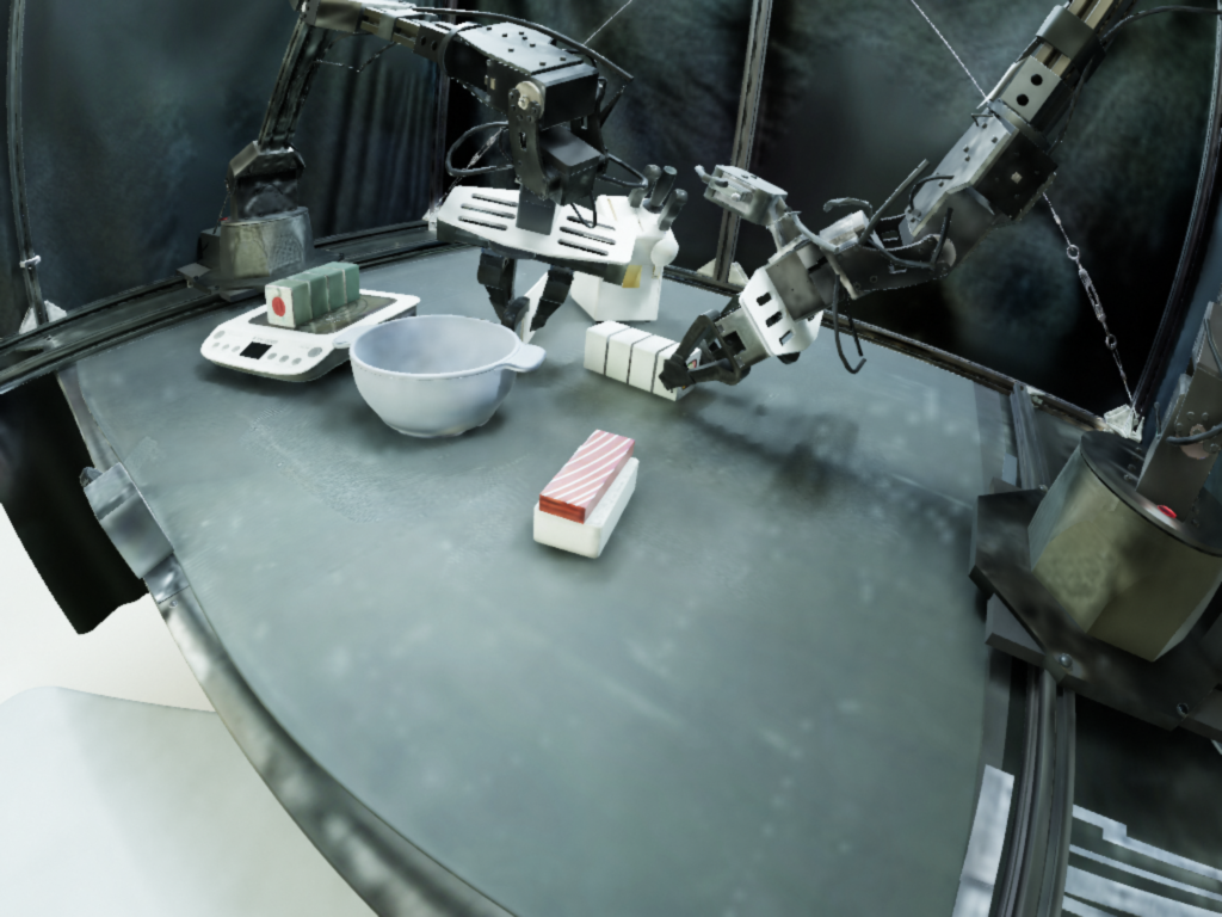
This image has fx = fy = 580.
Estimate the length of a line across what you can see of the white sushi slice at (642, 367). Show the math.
Real span ≈ 4.8 cm
Edge pixels: (634, 386), (658, 336)
Apparent span = sqrt((658 - 634)^2 + (386 - 336)^2) = 55 px
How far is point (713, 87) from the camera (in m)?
0.68
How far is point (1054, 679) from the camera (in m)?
0.21
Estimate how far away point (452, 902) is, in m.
0.14
